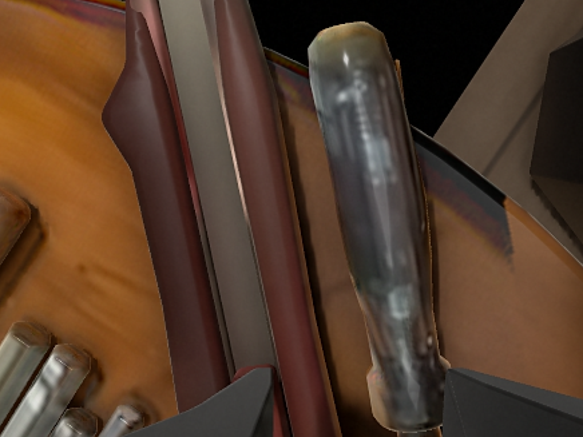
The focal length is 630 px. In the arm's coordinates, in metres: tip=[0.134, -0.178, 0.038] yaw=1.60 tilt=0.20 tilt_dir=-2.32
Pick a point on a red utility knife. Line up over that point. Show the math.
Red utility knife: pixel (207, 251)
Spot straight below the gripper: (358, 325)
Offset right in the image: about -0.032 m
Offset up in the image: about 0.017 m
Image right, in the arm's axes = (cos(yaw), sin(yaw)) = (cos(1.60), sin(1.60)) = (-0.029, 1.000)
Image up, in the arm's axes = (-sin(yaw), cos(yaw)) = (-1.000, -0.029)
Move = offset right * image right + offset up * image up = -0.032 * (-0.029, 1.000) + 0.017 * (-1.000, -0.029) = (-0.016, -0.032) m
New position = tip + move = (0.134, -0.178) + (-0.016, -0.032) = (0.118, -0.210) m
Distance to move = sqrt((-0.016)^2 + (-0.032)^2) = 0.036 m
Lined up already (within 0.02 m)? 0.036 >= 0.02, so no
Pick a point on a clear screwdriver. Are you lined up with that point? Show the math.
Clear screwdriver: pixel (413, 377)
Spot straight below the gripper: (358, 325)
Offset right in the image: about 0.010 m
Offset up in the image: about -0.006 m
Image right, in the arm's axes = (cos(yaw), sin(yaw)) = (cos(1.60), sin(1.60)) = (-0.029, 1.000)
Image up, in the arm's axes = (-sin(yaw), cos(yaw)) = (-1.000, -0.029)
Move = offset right * image right + offset up * image up = 0.010 * (-0.029, 1.000) + (-0.006) * (-1.000, -0.029) = (0.006, 0.010) m
New position = tip + move = (0.134, -0.178) + (0.006, 0.010) = (0.140, -0.168) m
Distance to move = sqrt(0.006^2 + 0.010^2) = 0.012 m
Lined up (within 0.02 m)? 0.012 < 0.02, so yes
